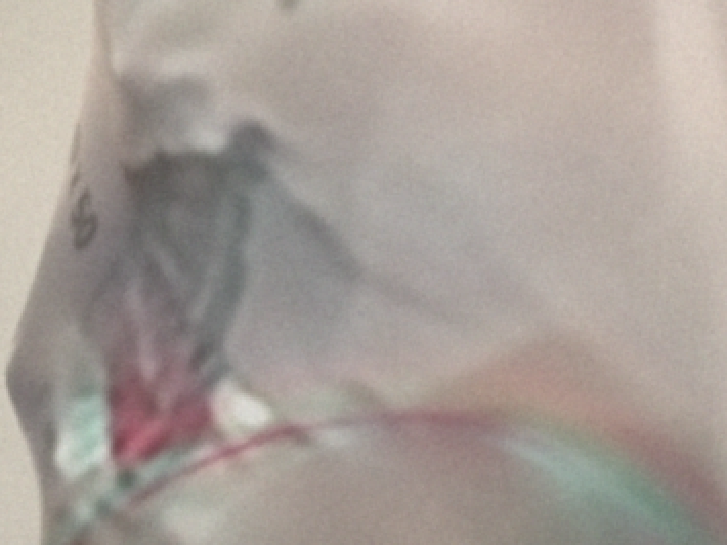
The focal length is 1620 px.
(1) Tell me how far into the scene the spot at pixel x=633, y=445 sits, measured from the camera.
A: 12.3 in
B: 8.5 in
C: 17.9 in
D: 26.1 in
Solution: B
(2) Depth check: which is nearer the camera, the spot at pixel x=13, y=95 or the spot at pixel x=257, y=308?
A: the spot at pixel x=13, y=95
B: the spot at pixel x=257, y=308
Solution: B
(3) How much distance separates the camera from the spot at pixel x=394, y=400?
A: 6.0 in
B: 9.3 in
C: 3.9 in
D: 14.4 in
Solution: B
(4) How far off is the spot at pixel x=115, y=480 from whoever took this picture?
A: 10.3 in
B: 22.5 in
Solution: A
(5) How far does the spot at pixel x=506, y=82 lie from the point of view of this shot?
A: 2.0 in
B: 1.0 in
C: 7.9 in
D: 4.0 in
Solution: C
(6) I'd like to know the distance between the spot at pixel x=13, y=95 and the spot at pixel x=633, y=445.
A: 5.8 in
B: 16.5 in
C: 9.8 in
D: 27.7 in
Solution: B
